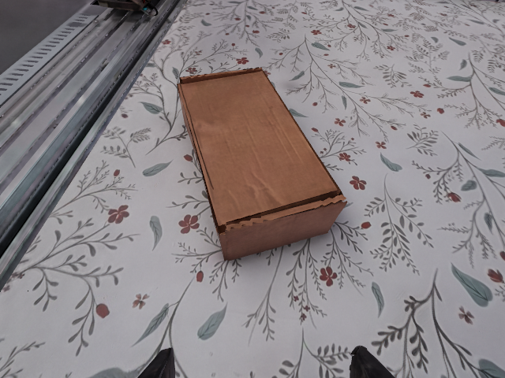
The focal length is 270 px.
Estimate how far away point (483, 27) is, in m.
0.51
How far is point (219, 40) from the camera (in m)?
0.43
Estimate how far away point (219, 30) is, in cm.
45.5
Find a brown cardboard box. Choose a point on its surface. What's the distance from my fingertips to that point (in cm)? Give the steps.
Where the fingertips would meet: pixel (263, 361), depth: about 8.9 cm
Brown cardboard box: pixel (259, 155), depth: about 21.7 cm
Ahead = object depth - fingertip depth = 21.7 - 8.9 = 12.8 cm
Right of the fingertips: about 0.2 cm
Down from the fingertips: about -8.4 cm
Straight-line distance = sqrt(ahead^2 + right^2 + down^2) = sqrt(12.8^2 + 0.2^2 + (-8.4)^2) = 15.3 cm
